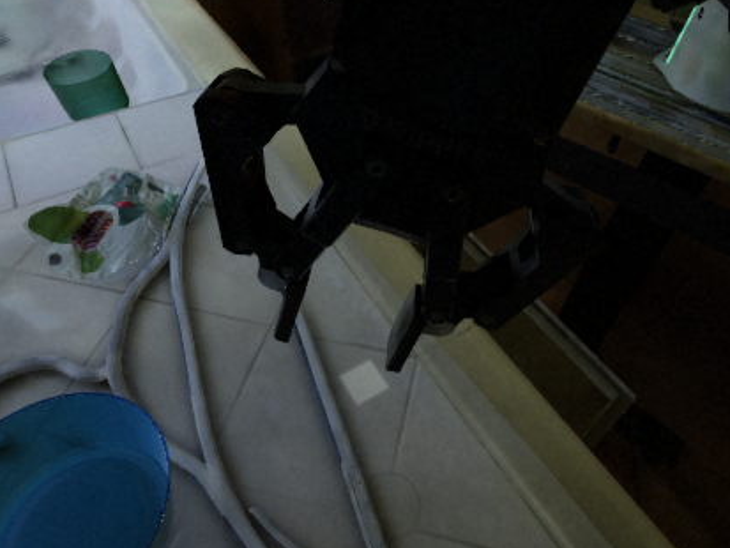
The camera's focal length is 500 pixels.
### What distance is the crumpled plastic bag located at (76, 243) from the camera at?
38.6 centimeters

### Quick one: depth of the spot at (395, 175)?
16.0 centimeters

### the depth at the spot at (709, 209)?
67.1 centimeters

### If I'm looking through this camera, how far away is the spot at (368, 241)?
42.0 centimeters

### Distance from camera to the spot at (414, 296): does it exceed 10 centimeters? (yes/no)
Yes

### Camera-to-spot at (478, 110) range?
12.2 centimeters

